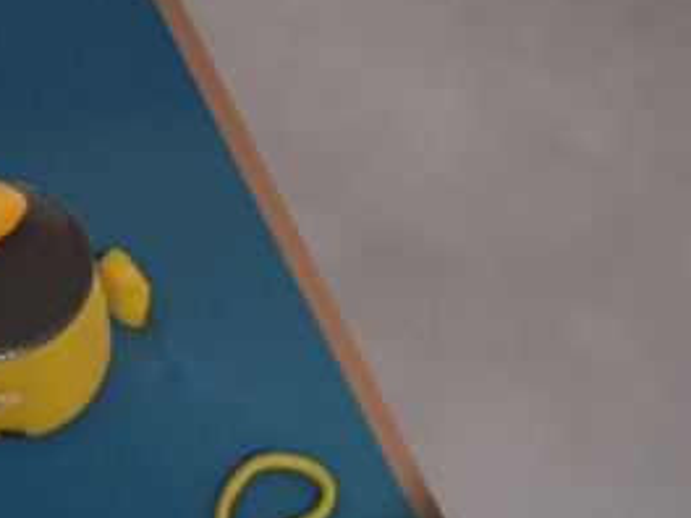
Input: Please report the distance between the lens and pixel x=22, y=506. [inches]
Output: 22.0 inches.
Input: closer to camera: the yellow appliance at x=61, y=375 or pixel x=255, y=359?
Output: The yellow appliance at x=61, y=375.
Input: does pixel x=100, y=113 sit closer to the lens than pixel x=244, y=514 does
(Y/N)
Output: N.
Input: Can you tell if pixel x=184, y=181 is closer to the camera than pixel x=111, y=375? (Y/N)
Output: N.
Input: Estimate how far the yellow appliance at x=61, y=375 lies from pixel x=22, y=506 in the physical scene. [inches]
Output: 4.1 inches.
Input: How far does the camera sit from pixel x=197, y=516 (inches)?
Output: 23.4 inches.
